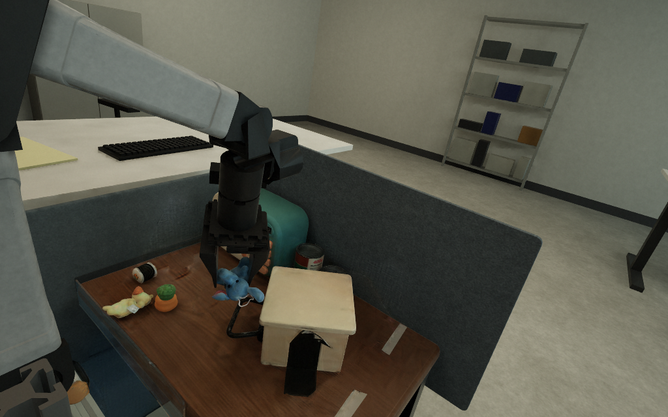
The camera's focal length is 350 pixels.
d(the cream box at pixel (314,301), the blue toy at pixel (235,293)) = 0.13 m
camera range to the blue toy at pixel (235,293) = 0.52 m
the surface at (595,400)–the computer keyboard at pixel (160,148) distance = 1.97 m
depth of the yellow plush duck toy at pixel (120,308) = 0.60 m
line length the yellow plush duck toy at pixel (120,308) to the surface at (518,312) = 1.96 m
camera range to the computer keyboard at pixel (160,148) = 1.22 m
distance the surface at (326,400) to the surface at (241,349) = 0.17 m
range to the surface at (73,193) = 0.87 m
